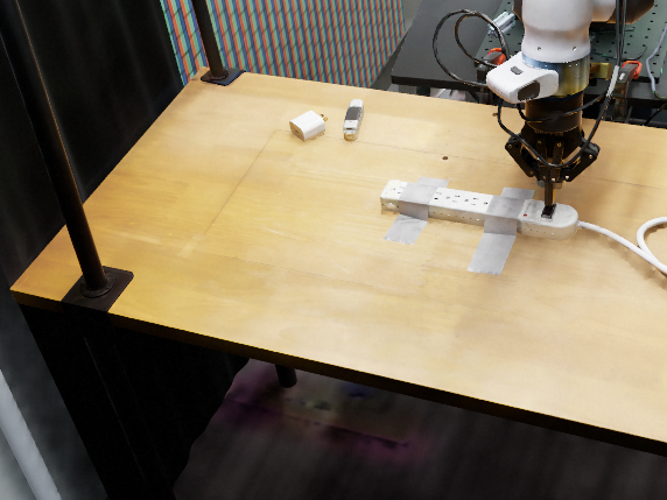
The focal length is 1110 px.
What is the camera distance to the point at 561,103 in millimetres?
1424

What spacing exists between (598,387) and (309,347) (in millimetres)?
378

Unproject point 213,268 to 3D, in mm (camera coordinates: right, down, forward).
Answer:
(-173, 27, 1611)

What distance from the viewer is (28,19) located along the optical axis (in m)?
1.629

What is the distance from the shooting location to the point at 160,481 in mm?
1943

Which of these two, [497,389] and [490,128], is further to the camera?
[490,128]

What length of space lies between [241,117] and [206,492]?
2.647ft

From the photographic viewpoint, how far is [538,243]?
61.40 inches

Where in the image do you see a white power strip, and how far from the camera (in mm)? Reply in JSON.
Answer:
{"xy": [528, 225], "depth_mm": 1557}

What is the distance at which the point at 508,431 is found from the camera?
225.3 cm

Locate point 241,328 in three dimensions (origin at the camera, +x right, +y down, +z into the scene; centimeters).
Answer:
(-12.4, 10.7, 151.3)

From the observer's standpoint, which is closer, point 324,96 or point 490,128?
point 490,128

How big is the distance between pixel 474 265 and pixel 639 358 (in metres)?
0.275

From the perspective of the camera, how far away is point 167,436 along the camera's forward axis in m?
2.204

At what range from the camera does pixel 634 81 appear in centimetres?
178.4

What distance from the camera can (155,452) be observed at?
1.906 meters

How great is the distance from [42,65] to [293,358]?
0.602 m

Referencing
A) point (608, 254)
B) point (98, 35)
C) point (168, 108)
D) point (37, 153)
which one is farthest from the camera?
point (168, 108)
